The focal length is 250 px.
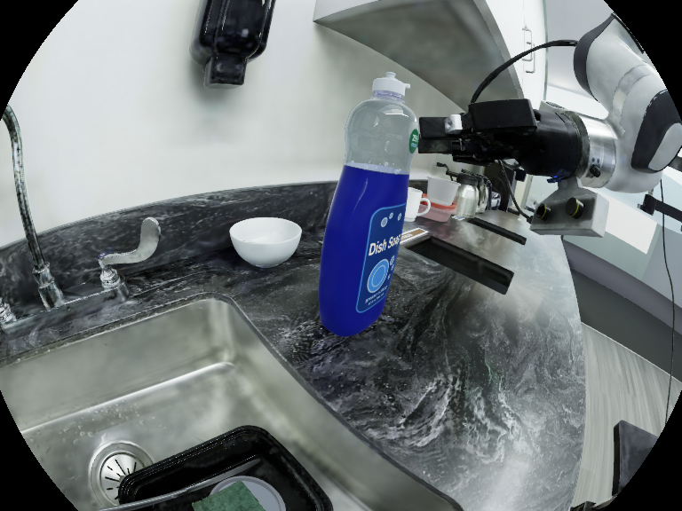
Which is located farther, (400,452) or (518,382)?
(518,382)

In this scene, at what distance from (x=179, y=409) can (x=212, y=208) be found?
1.060 feet

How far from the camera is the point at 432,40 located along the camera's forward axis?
0.360 meters

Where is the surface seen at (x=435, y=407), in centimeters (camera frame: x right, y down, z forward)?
(8.8, 14.1, 19.4)

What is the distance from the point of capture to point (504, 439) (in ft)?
0.503

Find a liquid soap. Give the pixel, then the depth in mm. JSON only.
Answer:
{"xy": [370, 130], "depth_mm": 182}

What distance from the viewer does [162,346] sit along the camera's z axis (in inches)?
10.92

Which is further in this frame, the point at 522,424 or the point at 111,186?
the point at 111,186

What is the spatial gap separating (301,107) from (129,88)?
0.321m

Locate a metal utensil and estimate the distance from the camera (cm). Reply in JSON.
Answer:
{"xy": [181, 491], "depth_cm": 14.1}

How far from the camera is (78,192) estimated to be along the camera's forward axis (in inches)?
8.42

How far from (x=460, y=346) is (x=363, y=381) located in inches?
5.29

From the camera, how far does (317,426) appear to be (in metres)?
0.228

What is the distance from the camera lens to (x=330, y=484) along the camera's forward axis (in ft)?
0.705

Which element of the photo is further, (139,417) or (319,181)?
(319,181)

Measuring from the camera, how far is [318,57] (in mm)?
401

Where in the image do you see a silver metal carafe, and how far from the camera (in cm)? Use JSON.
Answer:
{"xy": [470, 197], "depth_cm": 82.6}

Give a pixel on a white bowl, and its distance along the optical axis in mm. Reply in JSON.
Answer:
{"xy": [272, 247], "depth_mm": 349}

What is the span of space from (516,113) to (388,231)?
0.524 ft

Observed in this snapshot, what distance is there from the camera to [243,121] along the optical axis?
14.57 inches

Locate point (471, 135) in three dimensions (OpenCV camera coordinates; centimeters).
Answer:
(11.8, -10.8, 18.9)
